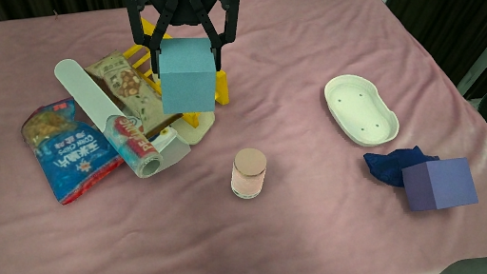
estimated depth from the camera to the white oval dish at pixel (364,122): 0.731 m.
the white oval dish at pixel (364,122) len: 0.161 m.
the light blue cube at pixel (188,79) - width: 0.068 m.
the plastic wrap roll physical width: 0.044 m.
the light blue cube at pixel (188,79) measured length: 0.099 m.
